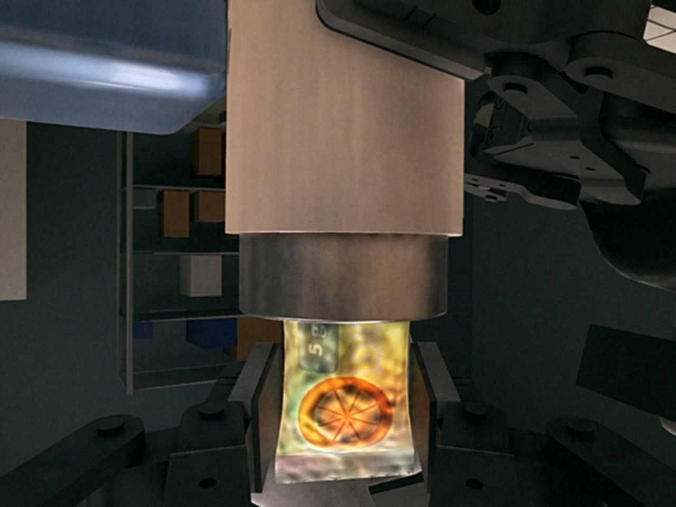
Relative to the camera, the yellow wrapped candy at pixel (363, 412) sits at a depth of 14.7 centimetres.
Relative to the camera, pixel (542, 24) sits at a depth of 10.8 centimetres.
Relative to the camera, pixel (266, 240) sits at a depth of 12.8 centimetres.
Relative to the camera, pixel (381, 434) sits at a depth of 15.1 centimetres.
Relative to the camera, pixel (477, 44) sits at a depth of 11.4 centimetres.
